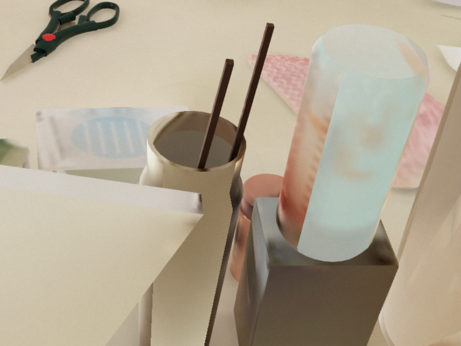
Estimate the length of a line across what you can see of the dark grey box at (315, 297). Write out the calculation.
Real size: about 9.9 cm
Edges: (238, 283), (380, 310)
Apparent size = sqrt((380 - 238)^2 + (310 - 283)^2) = 145 px
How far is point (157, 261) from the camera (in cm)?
32.1
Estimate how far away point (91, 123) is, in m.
0.550
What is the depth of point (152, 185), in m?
0.378
